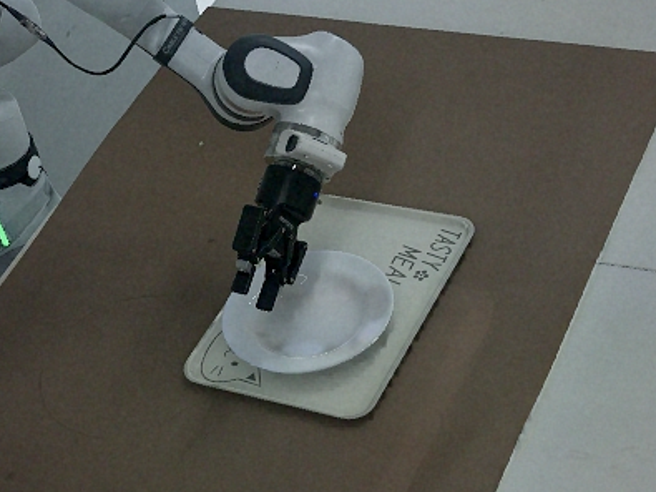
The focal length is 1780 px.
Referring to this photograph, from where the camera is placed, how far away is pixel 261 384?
225.5cm

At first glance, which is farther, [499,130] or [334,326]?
[499,130]

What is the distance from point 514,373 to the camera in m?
2.200

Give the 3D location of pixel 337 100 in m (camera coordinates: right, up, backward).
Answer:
(0.012, 0.180, -2.211)

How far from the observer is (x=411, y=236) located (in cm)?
241.8

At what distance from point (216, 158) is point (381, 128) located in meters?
0.246

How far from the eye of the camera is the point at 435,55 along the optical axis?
2.726 metres

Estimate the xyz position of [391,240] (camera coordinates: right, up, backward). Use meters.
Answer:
(0.086, 0.008, -2.419)

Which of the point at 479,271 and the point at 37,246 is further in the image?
the point at 37,246

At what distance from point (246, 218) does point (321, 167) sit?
0.113 m

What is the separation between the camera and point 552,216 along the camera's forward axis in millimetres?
2407

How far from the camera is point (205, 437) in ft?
7.244

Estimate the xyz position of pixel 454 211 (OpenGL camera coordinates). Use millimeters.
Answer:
(173, 47, -2448)

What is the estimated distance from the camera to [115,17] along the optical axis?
2.212 m

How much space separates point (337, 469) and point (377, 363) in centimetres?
17.4

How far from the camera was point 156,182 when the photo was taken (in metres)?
2.608

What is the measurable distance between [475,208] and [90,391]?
58.2 centimetres

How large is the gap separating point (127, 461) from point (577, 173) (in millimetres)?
745

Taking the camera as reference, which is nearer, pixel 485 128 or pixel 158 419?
pixel 158 419

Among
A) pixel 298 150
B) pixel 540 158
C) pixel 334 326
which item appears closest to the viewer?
pixel 298 150

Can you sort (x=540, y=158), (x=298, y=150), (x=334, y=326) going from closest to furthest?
1. (x=298, y=150)
2. (x=334, y=326)
3. (x=540, y=158)

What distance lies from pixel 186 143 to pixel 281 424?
0.613m

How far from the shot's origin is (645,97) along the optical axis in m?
2.570
